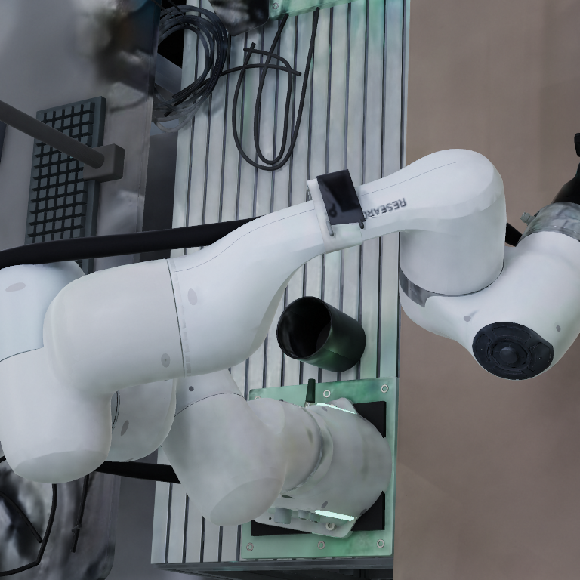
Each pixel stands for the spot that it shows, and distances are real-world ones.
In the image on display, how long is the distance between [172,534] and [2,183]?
668mm

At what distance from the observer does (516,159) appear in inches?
70.50

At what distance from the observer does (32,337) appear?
4.449 ft

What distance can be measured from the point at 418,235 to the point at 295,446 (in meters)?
0.516

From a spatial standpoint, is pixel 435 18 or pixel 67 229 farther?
pixel 67 229

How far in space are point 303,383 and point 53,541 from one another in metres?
0.441

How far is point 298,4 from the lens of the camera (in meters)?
2.215

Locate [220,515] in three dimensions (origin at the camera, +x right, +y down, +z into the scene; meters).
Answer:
(-0.076, 0.248, 1.611)

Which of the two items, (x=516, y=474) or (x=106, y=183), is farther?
(x=106, y=183)

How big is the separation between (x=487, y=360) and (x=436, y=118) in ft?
2.075

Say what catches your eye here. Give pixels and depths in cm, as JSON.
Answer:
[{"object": "black cup", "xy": [307, 330], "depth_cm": 202.7}]

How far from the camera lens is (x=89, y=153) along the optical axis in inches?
87.03

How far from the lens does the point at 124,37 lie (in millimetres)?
2322

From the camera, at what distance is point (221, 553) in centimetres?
204.6

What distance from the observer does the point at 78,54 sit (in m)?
2.368

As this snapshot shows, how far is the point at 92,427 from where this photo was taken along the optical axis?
1.346 metres

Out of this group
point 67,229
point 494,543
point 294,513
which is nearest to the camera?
point 494,543

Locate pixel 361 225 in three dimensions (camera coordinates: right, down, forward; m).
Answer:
(0.062, -0.056, 1.275)
